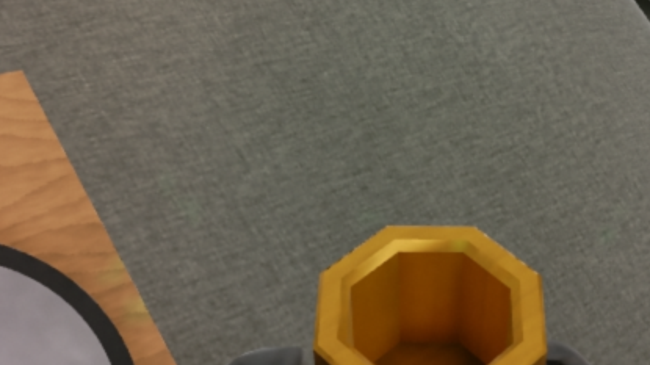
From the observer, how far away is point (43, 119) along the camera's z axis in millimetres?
301

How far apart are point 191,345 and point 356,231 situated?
84 millimetres

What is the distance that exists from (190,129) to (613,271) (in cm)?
19.3

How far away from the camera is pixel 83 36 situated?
429mm

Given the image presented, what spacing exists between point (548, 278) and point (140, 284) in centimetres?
17.7

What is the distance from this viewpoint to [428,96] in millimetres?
508

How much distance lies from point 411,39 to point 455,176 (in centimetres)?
6.5

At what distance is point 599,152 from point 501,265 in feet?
1.58

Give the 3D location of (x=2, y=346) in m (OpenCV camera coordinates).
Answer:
(-0.064, 0.033, 0.262)

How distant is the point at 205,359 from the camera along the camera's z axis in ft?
1.27

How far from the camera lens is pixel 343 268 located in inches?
3.43

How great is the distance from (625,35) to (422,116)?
0.586ft

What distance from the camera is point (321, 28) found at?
495 millimetres

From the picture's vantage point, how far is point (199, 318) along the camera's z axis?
1.291 ft

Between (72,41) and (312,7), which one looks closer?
(72,41)

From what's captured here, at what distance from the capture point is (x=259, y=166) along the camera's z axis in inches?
17.25

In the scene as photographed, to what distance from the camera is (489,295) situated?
8.9 cm

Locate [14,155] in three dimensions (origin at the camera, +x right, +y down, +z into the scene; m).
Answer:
(-0.069, -0.006, 0.292)

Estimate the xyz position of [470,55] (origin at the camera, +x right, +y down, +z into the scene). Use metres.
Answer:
(0.062, -0.054, 0.539)
